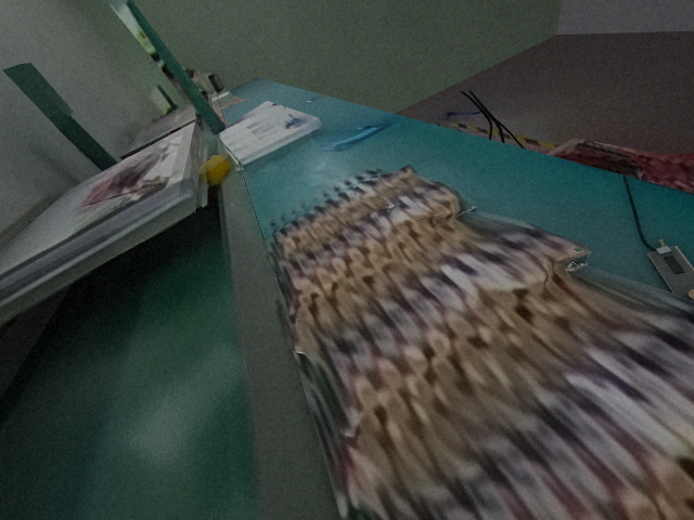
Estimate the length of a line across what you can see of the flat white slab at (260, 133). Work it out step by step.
Real size ≈ 20.2 cm
Edge pixels: (229, 152), (299, 111)
Size in the image = sqrt((299 - 229)^2 + (152 - 111)^2) = 81 px
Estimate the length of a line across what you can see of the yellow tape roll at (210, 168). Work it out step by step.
Real size ≈ 8.0 cm
Edge pixels: (201, 178), (232, 158)
Size in the image = sqrt((232 - 201)^2 + (178 - 158)^2) = 37 px
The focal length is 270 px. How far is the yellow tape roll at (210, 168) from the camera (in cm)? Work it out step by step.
Depth = focal length * real size / size in the image = 270 * 8.0 / 37 = 58.4 cm
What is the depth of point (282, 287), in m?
0.23
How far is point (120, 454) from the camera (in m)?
0.22
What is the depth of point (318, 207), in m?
0.30
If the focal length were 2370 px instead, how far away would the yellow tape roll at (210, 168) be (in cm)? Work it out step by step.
Depth = focal length * real size / size in the image = 2370 * 8.0 / 37 = 512.4 cm
